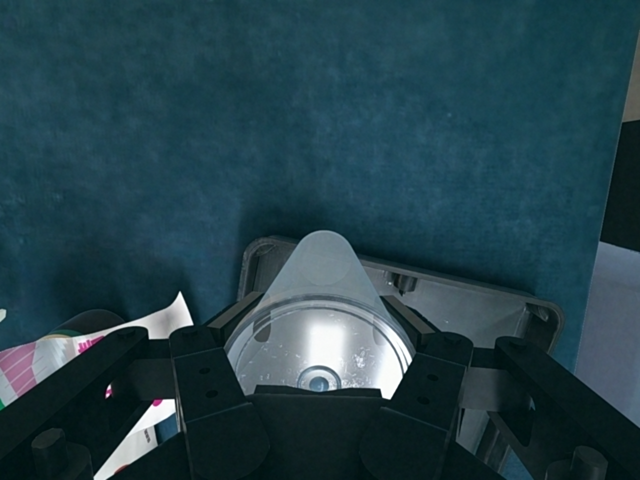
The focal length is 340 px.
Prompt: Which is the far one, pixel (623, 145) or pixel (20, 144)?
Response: Pixel (623, 145) is the farther one.

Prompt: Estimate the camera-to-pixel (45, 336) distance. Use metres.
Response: 0.274 m.

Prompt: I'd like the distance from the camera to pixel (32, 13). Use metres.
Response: I'd estimate 0.277 m.

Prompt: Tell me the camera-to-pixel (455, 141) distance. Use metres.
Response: Roughly 0.291 m.

